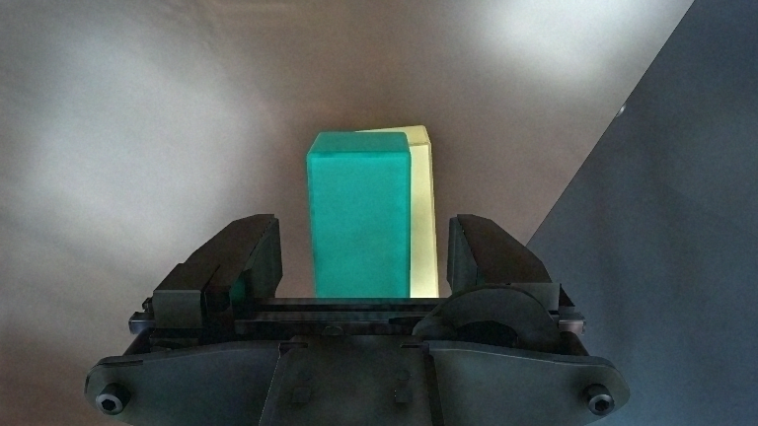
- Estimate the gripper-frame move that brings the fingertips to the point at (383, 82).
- 0.6 cm right, 4.4 cm up, 5.1 cm forward.
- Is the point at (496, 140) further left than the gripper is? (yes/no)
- No.
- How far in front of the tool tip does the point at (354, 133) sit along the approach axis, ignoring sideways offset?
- 1.8 cm.
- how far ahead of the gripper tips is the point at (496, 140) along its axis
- 5.1 cm.
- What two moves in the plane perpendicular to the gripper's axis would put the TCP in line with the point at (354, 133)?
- 0.4 cm left, 3.2 cm up.
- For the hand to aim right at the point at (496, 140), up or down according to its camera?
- Up.
